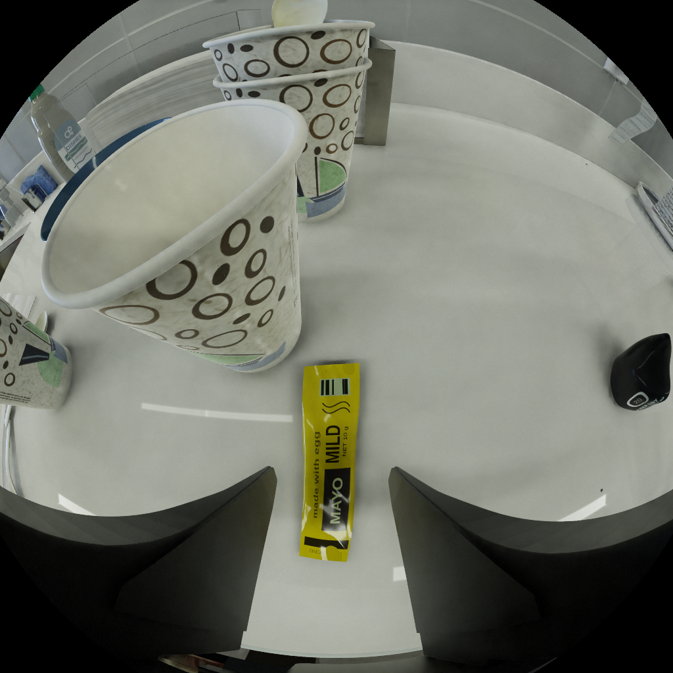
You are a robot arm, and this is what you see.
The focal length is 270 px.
Which is nearer to the camera, would you say: the napkin holder at pixel [377, 78] or the yellow packet at pixel [338, 412]? -> the yellow packet
How far does the spot at [346, 512] lie from the point of view of this shot? Roughly is fine. -> approximately 12 cm
whether the spot at [138, 303] is farther from the viewer than the spot at [275, 150] -> nope
